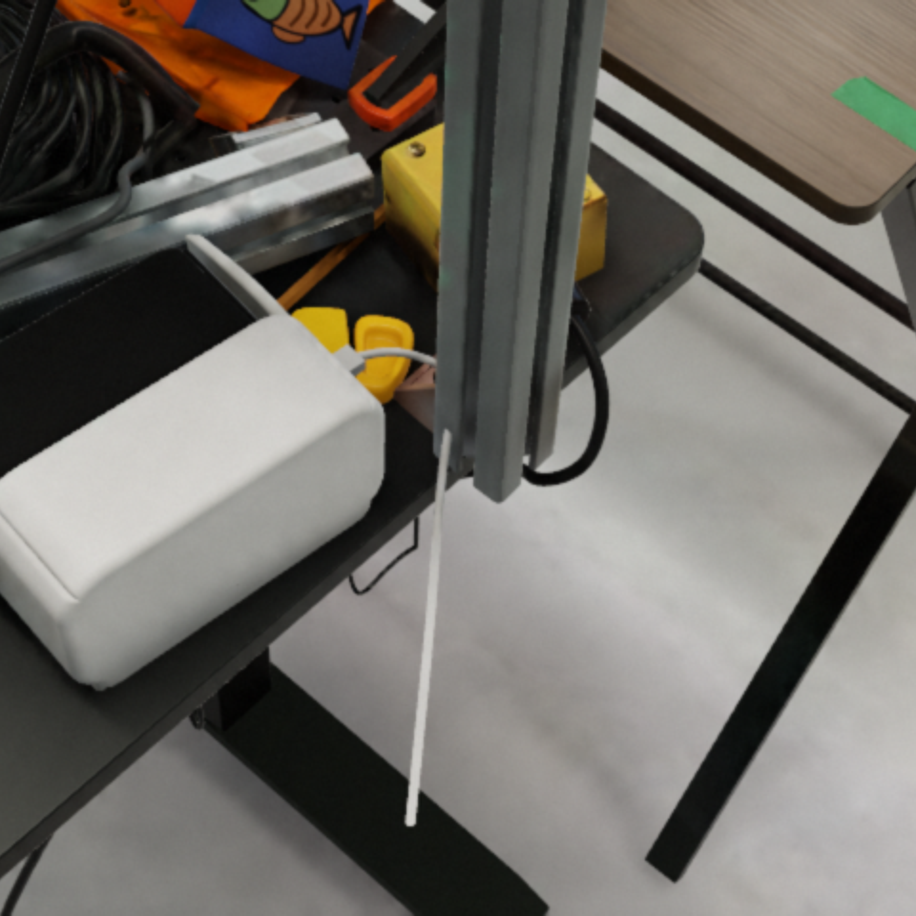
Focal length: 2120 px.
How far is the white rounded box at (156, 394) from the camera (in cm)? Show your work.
Real span ~ 13.6 cm
Edge pixels: (87, 292), (278, 574)
Span in pixels = sqrt((278 - 87)**2 + (574 - 292)**2) = 341 px
Distance from the camera = focal length * real span / span in pixels = 2120 * 13.6 / 341 = 84.6 cm
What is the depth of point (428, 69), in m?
1.012
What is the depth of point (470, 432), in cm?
90.3
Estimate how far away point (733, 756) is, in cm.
154.9
